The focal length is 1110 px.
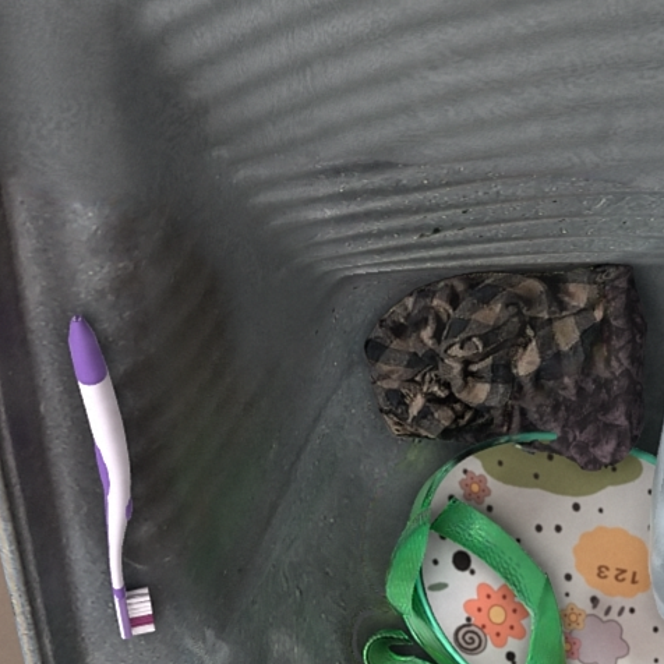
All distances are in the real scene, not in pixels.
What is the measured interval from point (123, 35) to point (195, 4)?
2.6 cm

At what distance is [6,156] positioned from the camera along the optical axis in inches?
14.74

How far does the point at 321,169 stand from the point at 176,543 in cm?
18.5

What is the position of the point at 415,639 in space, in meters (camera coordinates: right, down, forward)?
(0.049, 0.180, 0.654)

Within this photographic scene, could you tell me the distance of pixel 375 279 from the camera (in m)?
0.638

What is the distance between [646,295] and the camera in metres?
0.667

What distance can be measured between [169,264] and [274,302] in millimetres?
115

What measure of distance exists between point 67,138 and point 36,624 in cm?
23.0

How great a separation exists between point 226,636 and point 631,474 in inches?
9.82

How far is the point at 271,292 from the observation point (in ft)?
1.767

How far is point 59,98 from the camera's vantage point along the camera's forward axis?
1.198 ft

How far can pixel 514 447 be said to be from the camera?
2.157 feet

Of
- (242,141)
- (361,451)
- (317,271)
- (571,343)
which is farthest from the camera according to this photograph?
(361,451)

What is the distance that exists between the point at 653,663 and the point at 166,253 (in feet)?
1.261

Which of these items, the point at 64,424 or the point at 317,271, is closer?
the point at 64,424

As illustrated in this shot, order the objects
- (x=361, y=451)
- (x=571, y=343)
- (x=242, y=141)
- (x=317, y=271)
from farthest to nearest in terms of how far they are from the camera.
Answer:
(x=361, y=451)
(x=571, y=343)
(x=317, y=271)
(x=242, y=141)

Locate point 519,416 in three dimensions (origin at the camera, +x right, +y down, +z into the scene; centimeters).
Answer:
(11.4, 5.1, 66.8)

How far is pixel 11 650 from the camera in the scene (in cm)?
77.6

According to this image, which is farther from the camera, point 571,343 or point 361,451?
point 361,451

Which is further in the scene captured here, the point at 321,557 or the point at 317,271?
the point at 321,557

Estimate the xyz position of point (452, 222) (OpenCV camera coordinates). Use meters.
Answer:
(0.058, -0.052, 0.525)

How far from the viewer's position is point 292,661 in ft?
2.047

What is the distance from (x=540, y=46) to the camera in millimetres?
397
